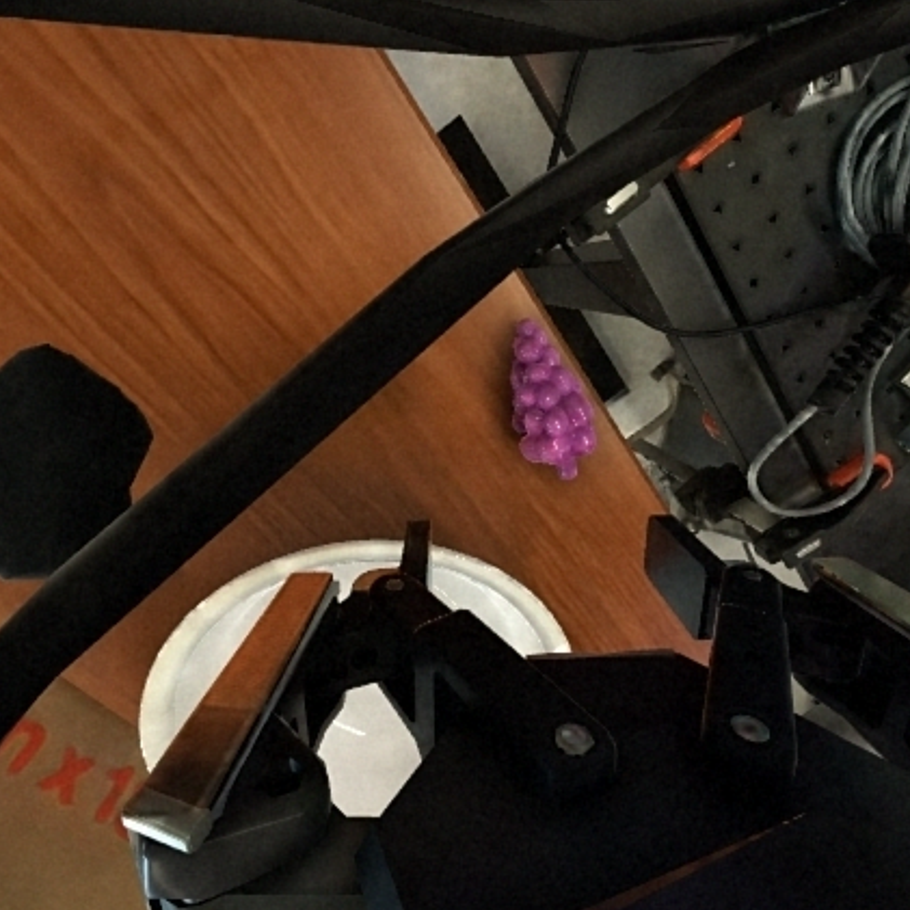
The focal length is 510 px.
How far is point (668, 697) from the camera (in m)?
0.087
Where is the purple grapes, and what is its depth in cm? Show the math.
Pixel: (552, 405)
Edge pixels: (545, 331), (558, 473)
Span in the image = √((558 - 545)² + (473 - 331)²) = 143 px
Actual span ≈ 7.3 cm
Depth = focal length × actual span / span in the image = 510 × 7.3 / 143 = 26.0 cm
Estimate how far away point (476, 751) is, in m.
0.076
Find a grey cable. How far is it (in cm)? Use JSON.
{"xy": [867, 381], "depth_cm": 33.0}
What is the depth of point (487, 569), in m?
0.223
